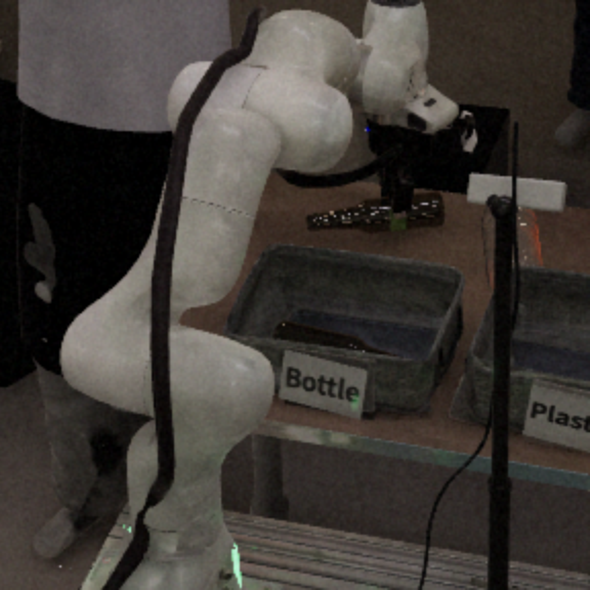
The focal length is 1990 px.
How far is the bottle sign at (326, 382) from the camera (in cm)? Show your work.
Actual size ≈ 12.4 cm
Edges: (280, 375), (374, 391)
Size in pixels = √((374 - 280)² + (391 - 375)²) = 95 px
Distance = focal length × actual size / size in pixels = 1990 × 12.4 / 95 = 259.7 cm
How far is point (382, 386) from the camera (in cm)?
253.1
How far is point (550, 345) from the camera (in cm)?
263.1
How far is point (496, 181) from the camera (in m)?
1.910
